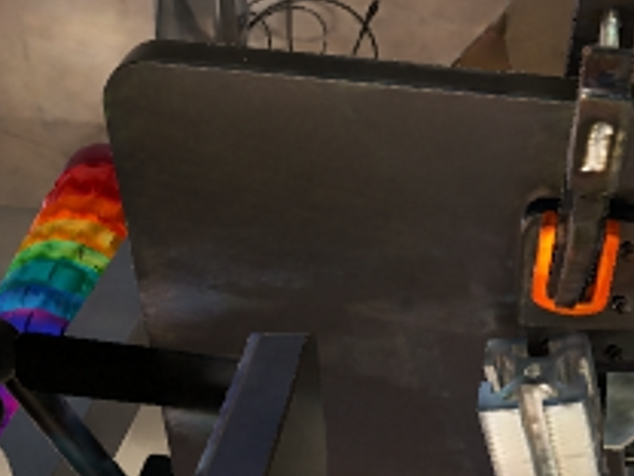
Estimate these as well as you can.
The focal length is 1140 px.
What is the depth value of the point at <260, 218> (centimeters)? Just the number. 44.8
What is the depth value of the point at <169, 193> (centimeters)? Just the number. 45.1
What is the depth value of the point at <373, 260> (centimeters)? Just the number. 44.8
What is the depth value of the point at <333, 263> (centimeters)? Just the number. 45.3
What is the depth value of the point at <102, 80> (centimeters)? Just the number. 130.6
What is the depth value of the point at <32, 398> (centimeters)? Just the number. 56.7
